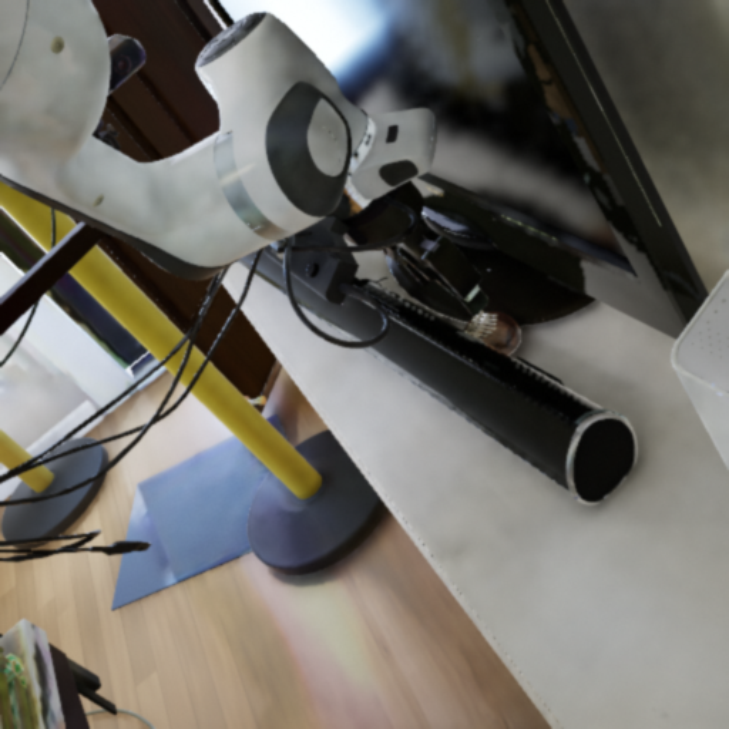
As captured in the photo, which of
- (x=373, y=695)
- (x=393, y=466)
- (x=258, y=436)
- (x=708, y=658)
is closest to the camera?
(x=708, y=658)

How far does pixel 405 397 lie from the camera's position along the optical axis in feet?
3.311

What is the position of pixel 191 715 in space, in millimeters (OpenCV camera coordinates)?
(-328, 666, 1745)

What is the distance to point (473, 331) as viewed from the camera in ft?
3.239

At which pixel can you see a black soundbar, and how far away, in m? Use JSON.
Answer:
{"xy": [588, 459], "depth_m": 0.743}

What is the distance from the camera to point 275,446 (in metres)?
1.802

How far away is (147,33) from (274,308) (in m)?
1.142

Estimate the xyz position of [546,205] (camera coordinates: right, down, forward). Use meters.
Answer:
(0.162, -0.142, 0.823)

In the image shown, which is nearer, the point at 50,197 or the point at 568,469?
the point at 50,197

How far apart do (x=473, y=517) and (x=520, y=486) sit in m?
0.051

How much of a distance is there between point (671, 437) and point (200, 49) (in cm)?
184.3

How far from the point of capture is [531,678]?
700 millimetres

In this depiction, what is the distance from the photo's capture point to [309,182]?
670 mm

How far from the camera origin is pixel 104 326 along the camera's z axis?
270.4 cm

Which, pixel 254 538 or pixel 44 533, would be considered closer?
pixel 254 538

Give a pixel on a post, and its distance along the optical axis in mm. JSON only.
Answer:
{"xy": [313, 524], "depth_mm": 1840}

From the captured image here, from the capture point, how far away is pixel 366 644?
1635 millimetres

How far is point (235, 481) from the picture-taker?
215.8 cm

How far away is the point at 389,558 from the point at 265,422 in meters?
0.354
